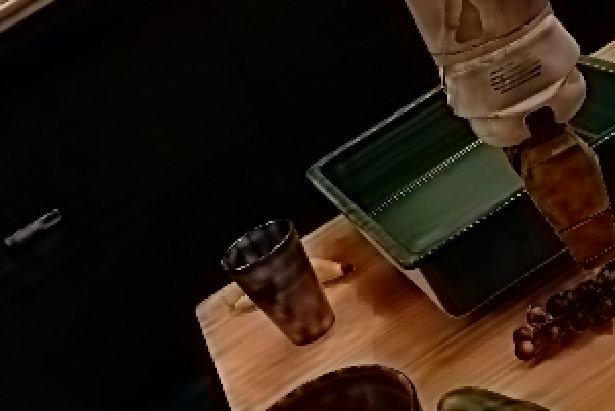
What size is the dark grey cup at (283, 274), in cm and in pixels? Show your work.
Actual size ≈ 11.6 cm
Opposite edges: (245, 233), (332, 326)
Size in the image = √((332 - 245)² + (326 - 233)²) = 127 px
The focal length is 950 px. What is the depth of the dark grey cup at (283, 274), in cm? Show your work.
Depth = focal length × actual size / size in the image = 950 × 11.6 / 127 = 86.8 cm
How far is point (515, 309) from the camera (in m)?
0.76
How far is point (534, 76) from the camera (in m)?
0.57
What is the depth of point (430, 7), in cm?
56.6
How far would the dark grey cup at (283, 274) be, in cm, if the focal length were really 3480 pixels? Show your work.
Depth = focal length × actual size / size in the image = 3480 × 11.6 / 127 = 317.9 cm
